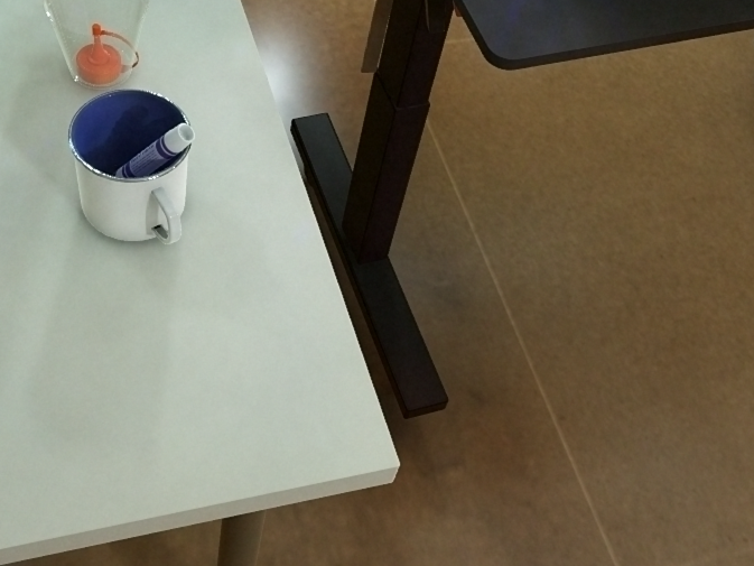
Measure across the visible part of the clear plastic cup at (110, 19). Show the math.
Physical span ≈ 8.6 cm
Opposite edges: (58, 41), (148, 4)
Apparent span = √((148 − 58)² + (41 − 4)²) = 97 px
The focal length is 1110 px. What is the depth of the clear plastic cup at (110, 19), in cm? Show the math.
Depth = focal length × physical span / apparent span = 1110 × 8.6 / 97 = 98.4 cm
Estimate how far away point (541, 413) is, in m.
1.71
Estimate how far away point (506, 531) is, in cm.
159.7
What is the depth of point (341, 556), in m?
1.56
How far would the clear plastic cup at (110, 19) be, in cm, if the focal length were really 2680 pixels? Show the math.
Depth = focal length × physical span / apparent span = 2680 × 8.6 / 97 = 237.6 cm
